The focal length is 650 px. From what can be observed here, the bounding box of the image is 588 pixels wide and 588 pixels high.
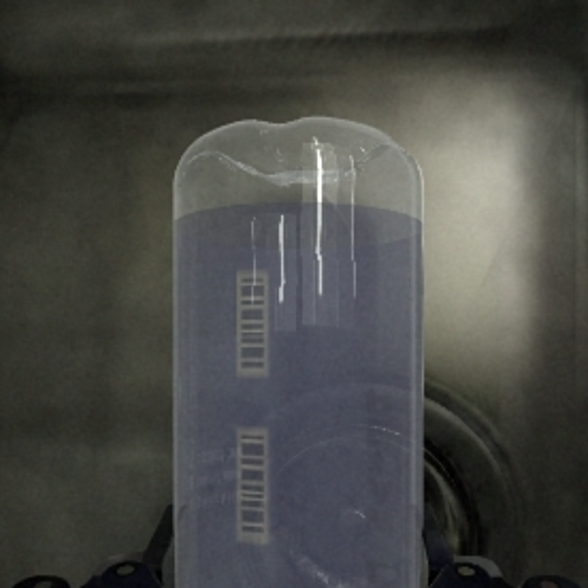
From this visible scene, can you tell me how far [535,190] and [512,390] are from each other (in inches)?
2.75

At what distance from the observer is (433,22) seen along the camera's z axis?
8.97 inches

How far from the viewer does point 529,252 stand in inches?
8.91

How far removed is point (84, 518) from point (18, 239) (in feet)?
0.334

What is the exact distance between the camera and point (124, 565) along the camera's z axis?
15.6cm

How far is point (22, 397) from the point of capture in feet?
0.762

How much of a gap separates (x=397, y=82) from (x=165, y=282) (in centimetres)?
10.6

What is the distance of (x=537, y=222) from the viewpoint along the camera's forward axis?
0.227 meters

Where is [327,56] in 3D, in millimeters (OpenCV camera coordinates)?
(12, -81, 233)

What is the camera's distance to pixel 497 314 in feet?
0.741

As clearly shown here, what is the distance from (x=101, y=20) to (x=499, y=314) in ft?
0.555

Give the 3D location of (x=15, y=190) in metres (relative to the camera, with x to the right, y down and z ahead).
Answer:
(-0.098, -0.035, 0.237)

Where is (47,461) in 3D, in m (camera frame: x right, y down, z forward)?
(-0.088, 0.060, 0.230)

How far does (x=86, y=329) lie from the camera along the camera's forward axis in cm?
23.3

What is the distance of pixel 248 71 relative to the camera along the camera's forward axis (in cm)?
23.5

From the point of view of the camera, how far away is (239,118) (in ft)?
0.770

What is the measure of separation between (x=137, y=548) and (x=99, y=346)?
0.074 metres
